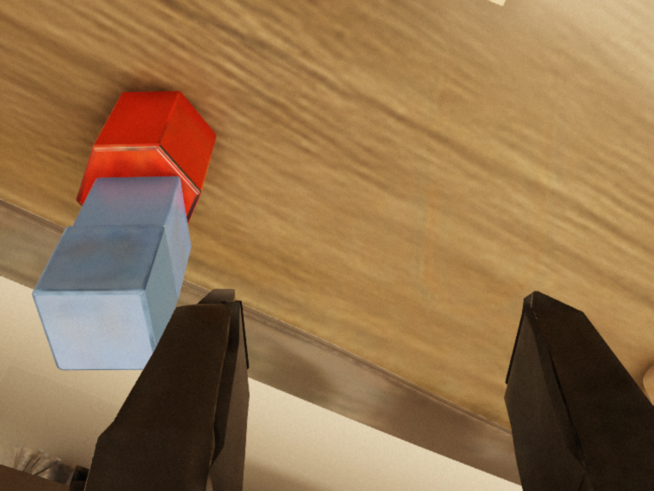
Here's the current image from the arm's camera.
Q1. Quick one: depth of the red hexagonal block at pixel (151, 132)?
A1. Around 23 cm.

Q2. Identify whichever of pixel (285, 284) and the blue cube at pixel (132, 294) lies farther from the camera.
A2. Pixel (285, 284).

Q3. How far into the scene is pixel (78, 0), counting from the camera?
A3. Around 23 cm.

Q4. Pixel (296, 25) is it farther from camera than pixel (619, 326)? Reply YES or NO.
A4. NO.

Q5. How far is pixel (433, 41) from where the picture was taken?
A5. Around 24 cm.

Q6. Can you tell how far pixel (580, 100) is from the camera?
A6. Around 26 cm.

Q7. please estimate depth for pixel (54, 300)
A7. Around 18 cm.

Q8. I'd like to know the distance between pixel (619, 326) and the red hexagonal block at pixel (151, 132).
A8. Around 23 cm.

